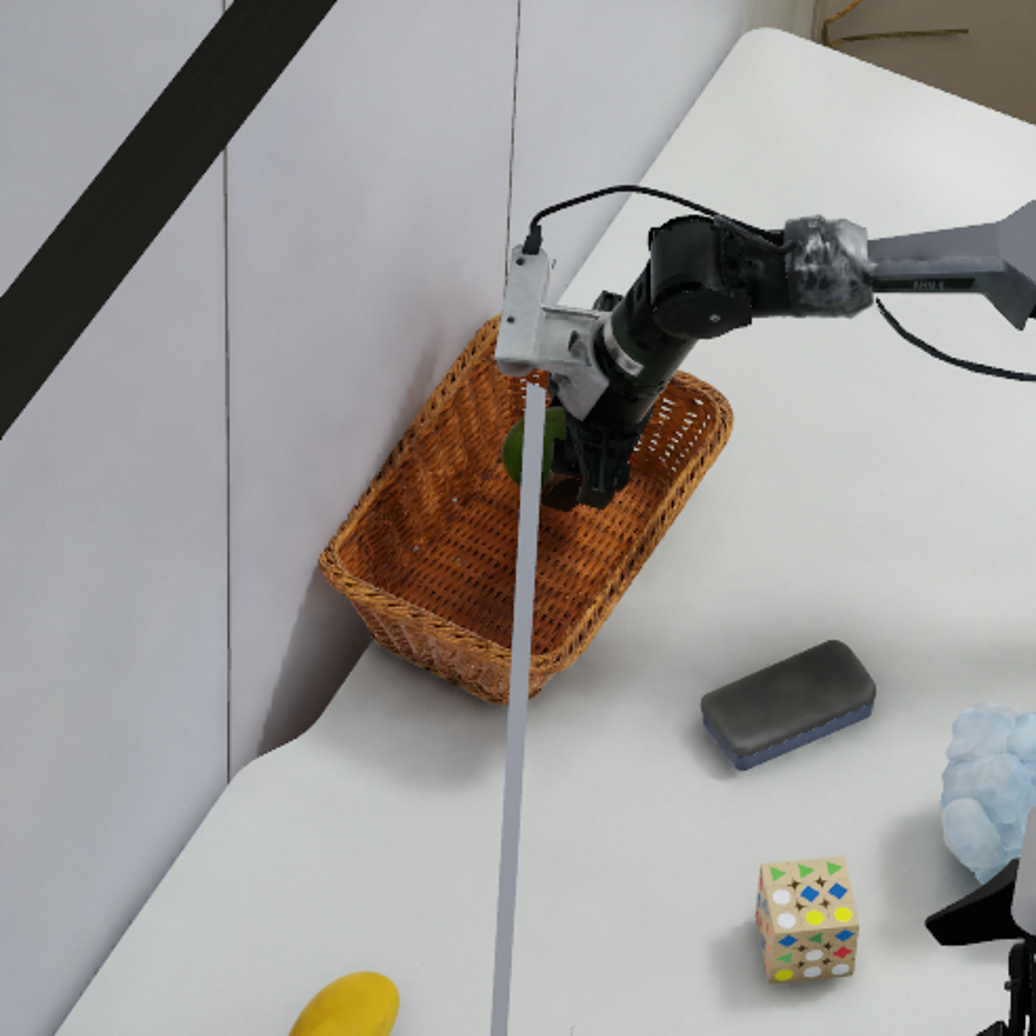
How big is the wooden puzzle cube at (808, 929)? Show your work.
Actual span ≈ 7.8 cm
Edge pixels: (801, 859), (813, 978)
Span in the image = √((813 - 801)² + (978 - 859)²) = 120 px
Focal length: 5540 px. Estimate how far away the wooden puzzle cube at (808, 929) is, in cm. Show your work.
Depth = focal length · actual span / span in the image = 5540 · 7.8 / 120 = 360.1 cm
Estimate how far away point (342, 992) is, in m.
3.475
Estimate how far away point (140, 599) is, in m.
3.359
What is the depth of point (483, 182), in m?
3.691
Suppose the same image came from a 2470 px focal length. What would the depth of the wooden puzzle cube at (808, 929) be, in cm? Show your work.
Depth = focal length · actual span / span in the image = 2470 · 7.8 / 120 = 160.6 cm
